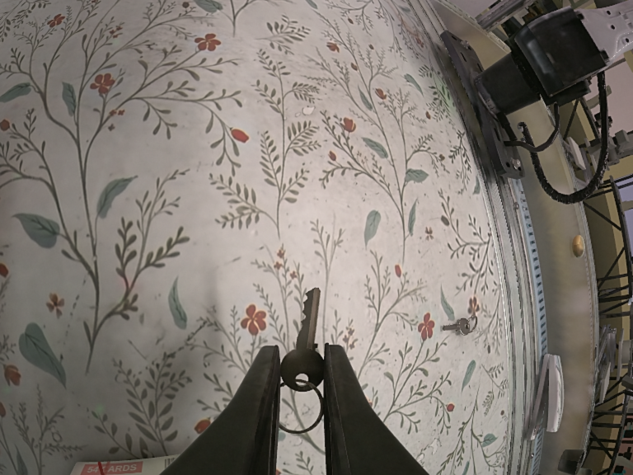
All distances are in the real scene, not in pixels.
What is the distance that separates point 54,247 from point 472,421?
327mm

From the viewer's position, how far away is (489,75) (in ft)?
0.800

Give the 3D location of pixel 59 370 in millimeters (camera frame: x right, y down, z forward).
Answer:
(-122, 63, 90)

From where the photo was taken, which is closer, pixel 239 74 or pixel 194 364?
pixel 194 364

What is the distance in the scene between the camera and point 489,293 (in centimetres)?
23.7

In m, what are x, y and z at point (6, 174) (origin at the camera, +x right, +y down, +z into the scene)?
(-0.165, -0.034, 0.089)

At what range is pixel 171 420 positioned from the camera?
110 millimetres

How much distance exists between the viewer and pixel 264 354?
8.9 centimetres

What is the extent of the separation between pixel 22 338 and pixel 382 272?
211mm

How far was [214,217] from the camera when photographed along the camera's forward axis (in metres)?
0.142

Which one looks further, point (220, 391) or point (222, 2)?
point (222, 2)

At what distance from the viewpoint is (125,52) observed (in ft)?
0.430

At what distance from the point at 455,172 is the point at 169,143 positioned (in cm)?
23.4

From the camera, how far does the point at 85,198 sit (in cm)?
11.2

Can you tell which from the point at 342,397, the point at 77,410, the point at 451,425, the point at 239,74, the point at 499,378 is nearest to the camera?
the point at 342,397

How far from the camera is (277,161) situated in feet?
0.540

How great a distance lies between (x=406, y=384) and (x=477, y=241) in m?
0.146
